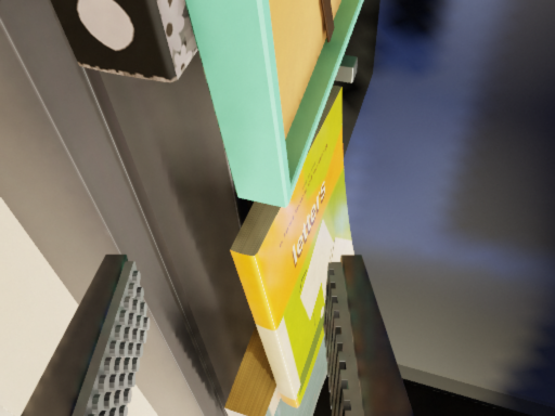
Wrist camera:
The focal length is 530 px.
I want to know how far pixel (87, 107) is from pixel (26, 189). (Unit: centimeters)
Straight-line distance, pixel (87, 107) to pixel (26, 189): 5.6 centimeters.
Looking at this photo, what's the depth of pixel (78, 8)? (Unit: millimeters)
Pixel (78, 8) appears at a camera distance of 105 millimeters.
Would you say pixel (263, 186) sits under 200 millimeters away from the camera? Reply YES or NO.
YES
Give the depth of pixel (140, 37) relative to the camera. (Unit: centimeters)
The distance from the camera to pixel (140, 37) is 10.6 centimeters.
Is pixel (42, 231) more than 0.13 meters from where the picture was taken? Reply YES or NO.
YES
